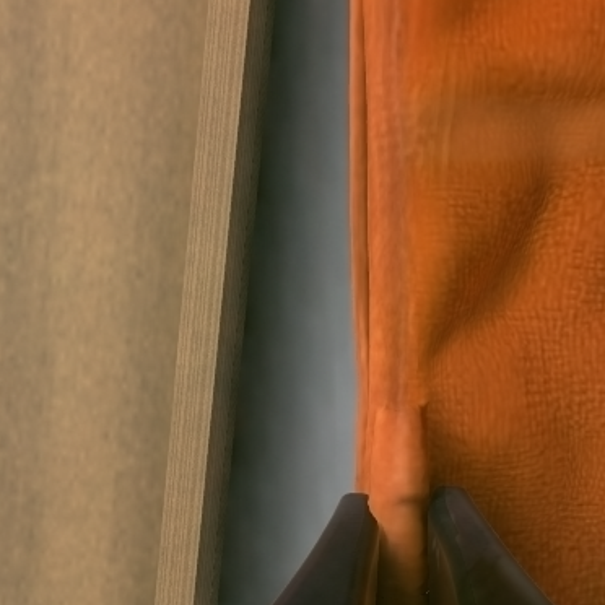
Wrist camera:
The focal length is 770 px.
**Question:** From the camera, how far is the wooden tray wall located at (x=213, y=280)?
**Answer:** 161mm or so.

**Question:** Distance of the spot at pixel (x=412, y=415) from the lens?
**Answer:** It's roughly 115mm from the lens.

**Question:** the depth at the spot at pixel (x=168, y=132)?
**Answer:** Roughly 180mm.

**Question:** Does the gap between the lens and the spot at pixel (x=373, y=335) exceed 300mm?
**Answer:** no

